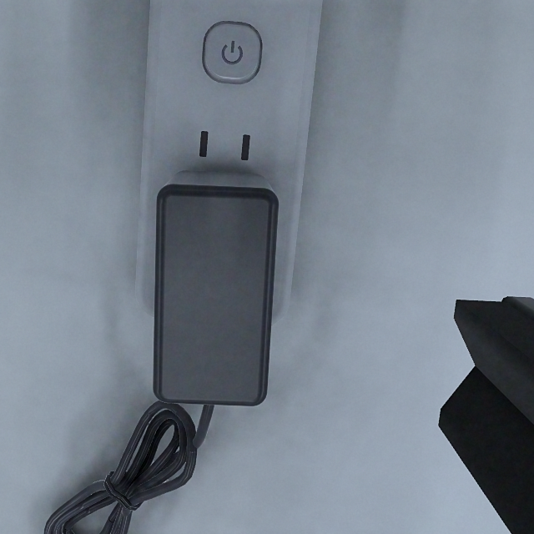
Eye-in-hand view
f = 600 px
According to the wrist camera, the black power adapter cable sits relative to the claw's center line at 9 cm down.
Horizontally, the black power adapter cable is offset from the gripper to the left.
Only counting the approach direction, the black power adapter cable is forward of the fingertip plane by 10 cm.
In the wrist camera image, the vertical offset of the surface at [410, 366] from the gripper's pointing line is 6 cm down.
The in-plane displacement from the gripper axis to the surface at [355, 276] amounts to 5 cm right and 2 cm down.
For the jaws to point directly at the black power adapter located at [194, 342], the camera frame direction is down.
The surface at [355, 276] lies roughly 13 cm from the fingertips.
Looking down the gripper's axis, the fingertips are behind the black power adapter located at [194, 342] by 4 cm.
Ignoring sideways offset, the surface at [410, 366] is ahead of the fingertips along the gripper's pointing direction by 11 cm.
